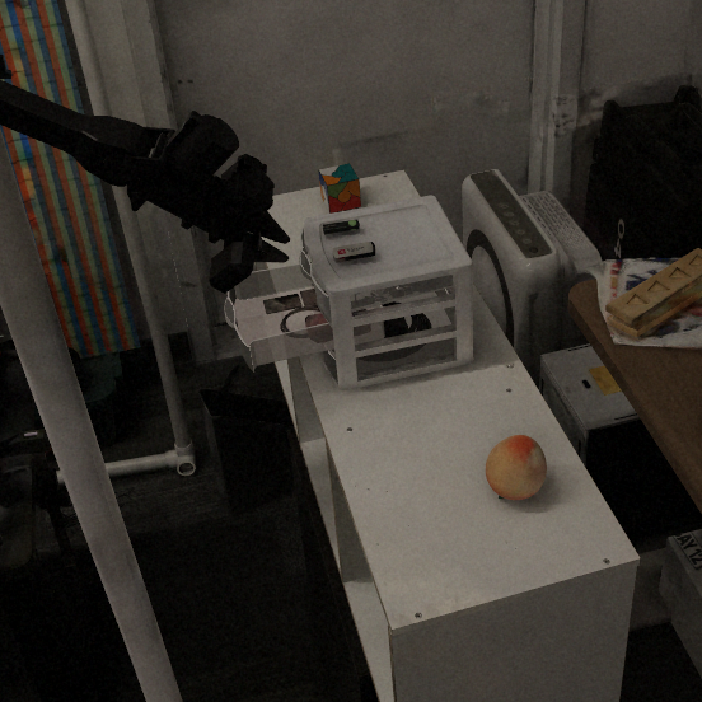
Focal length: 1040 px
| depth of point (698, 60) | 2.4 meters |
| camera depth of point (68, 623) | 2.1 meters |
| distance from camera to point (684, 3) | 2.4 meters |
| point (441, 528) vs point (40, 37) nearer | point (441, 528) |
